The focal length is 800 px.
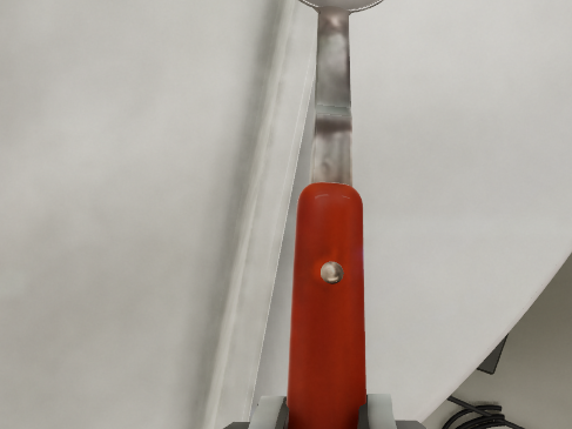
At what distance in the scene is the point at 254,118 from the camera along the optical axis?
31.6 centimetres

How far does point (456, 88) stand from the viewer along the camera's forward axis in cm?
32.2

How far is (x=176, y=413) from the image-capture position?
318 mm

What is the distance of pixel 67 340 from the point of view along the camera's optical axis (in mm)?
317

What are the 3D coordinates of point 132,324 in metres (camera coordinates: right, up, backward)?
(-0.060, -0.043, -0.317)

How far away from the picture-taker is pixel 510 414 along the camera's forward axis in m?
1.079

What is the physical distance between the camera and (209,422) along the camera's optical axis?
30.2cm

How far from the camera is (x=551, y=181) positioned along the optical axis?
32.2 centimetres

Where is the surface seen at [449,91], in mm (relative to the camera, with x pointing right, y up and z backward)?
(66, 50, -322)

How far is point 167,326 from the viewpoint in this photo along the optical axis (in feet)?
1.042

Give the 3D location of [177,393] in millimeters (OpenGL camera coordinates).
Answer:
(-42, -70, -318)

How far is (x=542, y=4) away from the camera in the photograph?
322 millimetres

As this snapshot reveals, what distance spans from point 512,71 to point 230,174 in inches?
4.79
